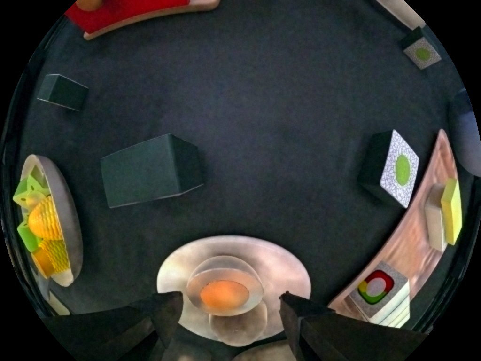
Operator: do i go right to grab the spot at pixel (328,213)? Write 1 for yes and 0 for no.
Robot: 1
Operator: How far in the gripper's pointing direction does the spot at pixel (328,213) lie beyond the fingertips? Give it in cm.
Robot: Roughly 2.5 centimetres
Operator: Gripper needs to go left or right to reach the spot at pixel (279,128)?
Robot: Right
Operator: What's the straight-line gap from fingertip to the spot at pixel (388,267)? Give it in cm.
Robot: Roughly 11.3 centimetres
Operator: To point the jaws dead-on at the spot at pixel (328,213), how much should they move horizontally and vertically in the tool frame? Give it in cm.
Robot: Right by 5.8 centimetres, up by 3.5 centimetres
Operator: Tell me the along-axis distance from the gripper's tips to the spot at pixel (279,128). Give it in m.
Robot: Roughly 0.025 metres
